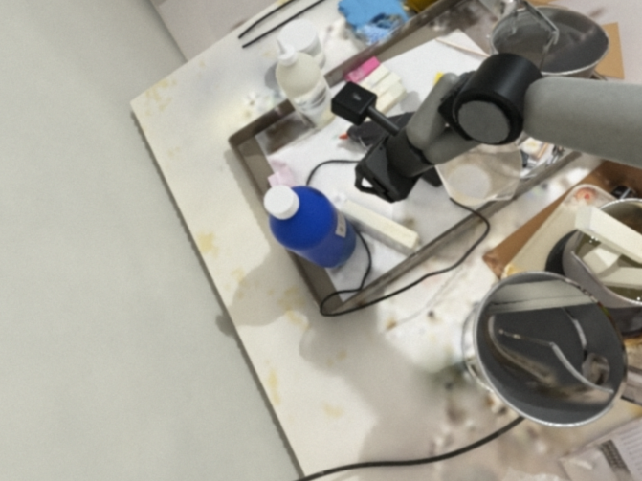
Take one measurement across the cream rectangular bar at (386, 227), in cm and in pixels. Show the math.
True span: about 14.7 cm
Edge pixels: (341, 205), (418, 243)
Span in pixels = sqrt((418 - 341)^2 + (243 - 205)^2) = 86 px
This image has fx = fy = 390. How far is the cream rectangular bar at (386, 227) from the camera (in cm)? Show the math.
Depth = focal length * true span / span in pixels = 390 * 14.7 / 86 = 66.7 cm
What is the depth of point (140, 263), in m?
0.581
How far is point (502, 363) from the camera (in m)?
0.463
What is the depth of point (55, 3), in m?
0.951
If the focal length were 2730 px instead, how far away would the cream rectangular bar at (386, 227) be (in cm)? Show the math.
Depth = focal length * true span / span in pixels = 2730 * 14.7 / 86 = 466.6 cm
